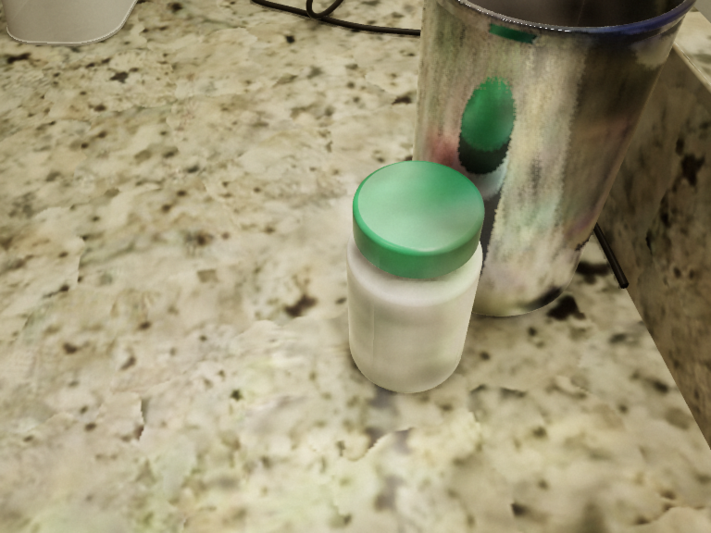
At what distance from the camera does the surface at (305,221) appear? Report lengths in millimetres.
I'd say 315 mm.
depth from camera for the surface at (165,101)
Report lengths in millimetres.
I'd estimate 381 mm.
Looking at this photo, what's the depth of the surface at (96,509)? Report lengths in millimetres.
It's about 226 mm away.
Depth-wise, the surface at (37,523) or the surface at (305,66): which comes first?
The closer one is the surface at (37,523).
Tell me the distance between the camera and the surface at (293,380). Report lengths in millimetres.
258 mm or so.
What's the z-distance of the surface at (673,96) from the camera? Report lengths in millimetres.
The surface at (673,96) sits about 234 mm away.
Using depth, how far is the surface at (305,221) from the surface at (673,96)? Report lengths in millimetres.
171 mm
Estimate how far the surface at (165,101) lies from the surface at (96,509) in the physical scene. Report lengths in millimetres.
Roughly 245 mm in a straight line.
